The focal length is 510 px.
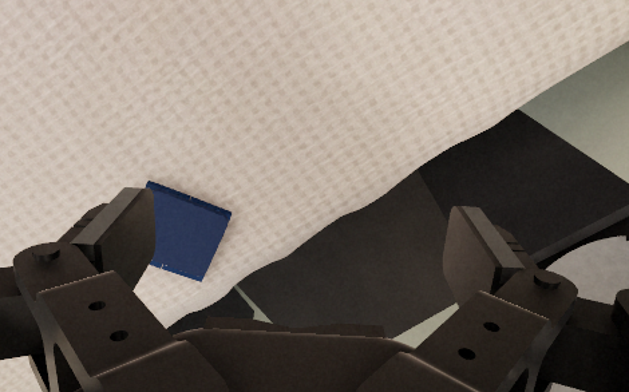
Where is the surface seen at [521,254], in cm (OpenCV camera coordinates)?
(5.1, 1.5, 12.6)

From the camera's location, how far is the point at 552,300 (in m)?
0.10

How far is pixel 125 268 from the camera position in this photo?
0.13 m

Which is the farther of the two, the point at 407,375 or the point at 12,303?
the point at 12,303

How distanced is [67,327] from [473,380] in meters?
0.06

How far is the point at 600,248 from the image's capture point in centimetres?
38.1

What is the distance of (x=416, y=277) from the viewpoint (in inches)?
43.82

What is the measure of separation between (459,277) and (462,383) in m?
0.07

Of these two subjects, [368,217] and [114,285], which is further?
[368,217]

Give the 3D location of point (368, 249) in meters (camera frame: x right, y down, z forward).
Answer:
(0.114, 0.113, 1.079)

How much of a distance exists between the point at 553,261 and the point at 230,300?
54.2cm

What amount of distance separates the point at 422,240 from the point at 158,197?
31.06 inches

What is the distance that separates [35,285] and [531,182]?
0.47 m

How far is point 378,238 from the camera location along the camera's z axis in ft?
3.51

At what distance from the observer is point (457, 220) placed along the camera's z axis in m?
0.14

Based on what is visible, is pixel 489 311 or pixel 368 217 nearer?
pixel 489 311

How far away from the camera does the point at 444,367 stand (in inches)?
2.81

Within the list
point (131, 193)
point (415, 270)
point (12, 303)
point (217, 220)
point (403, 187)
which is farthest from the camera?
point (415, 270)

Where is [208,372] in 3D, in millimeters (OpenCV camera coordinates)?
(-13, 22, 64)

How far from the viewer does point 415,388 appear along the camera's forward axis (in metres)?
0.06

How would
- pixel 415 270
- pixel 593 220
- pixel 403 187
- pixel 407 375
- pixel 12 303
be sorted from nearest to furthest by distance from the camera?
pixel 407 375
pixel 12 303
pixel 593 220
pixel 403 187
pixel 415 270

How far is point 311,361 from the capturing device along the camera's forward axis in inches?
3.13

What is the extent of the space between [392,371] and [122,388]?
3.3cm
